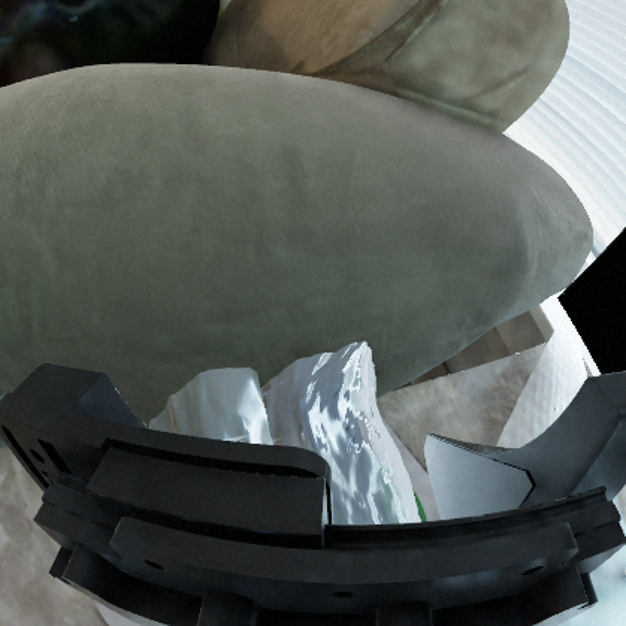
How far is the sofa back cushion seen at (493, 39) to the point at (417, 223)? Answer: About 173 mm.
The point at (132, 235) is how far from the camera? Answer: About 119 mm.
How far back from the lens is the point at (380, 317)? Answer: About 159 mm.
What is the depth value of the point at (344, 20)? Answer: About 194 mm.
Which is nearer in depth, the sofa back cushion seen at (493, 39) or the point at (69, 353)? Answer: The point at (69, 353).
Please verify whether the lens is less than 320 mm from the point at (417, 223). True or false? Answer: True.
